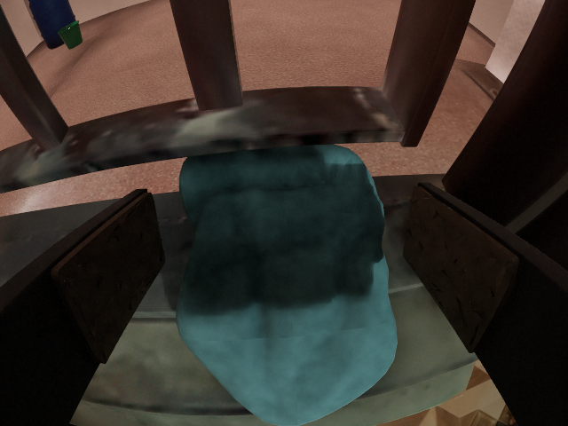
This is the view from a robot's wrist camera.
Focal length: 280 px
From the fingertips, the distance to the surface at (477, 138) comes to 3.6 inches.
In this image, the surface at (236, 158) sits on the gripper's left.
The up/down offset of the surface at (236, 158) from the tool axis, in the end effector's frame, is 0.7 inches up.
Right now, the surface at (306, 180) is 0.8 inches from the gripper tips.
